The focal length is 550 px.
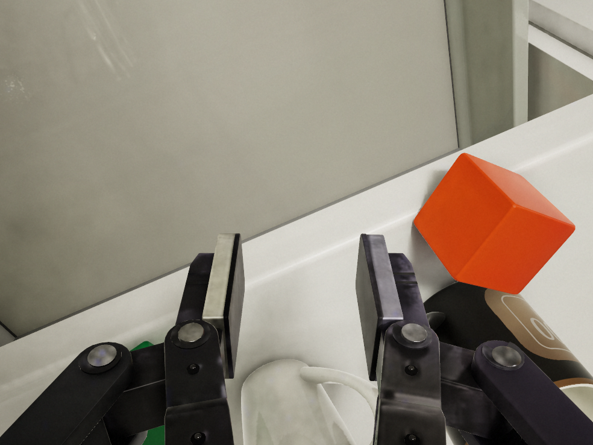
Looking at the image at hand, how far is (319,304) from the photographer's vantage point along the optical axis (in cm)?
33.4

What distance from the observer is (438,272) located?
348mm

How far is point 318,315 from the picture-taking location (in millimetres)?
340

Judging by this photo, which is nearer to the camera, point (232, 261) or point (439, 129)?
point (232, 261)

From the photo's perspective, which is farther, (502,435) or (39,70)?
(39,70)

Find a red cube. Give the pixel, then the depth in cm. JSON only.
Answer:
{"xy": [489, 224], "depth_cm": 26.5}

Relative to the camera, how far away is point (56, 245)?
49.0 centimetres

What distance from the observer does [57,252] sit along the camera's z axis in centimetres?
49.5

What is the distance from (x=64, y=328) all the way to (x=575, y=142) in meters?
0.32

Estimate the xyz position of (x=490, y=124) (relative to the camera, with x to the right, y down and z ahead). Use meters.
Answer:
(0.175, -0.088, 0.498)

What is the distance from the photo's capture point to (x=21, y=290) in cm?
50.9

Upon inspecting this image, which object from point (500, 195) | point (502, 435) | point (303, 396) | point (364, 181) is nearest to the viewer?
point (502, 435)

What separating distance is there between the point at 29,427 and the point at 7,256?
1.416 ft

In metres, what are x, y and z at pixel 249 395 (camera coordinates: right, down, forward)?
(-0.029, 0.107, 0.342)

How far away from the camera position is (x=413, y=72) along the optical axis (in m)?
0.49

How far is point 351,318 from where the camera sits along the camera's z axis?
351mm

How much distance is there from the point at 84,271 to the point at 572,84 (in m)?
0.44

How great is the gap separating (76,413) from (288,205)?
0.44 metres
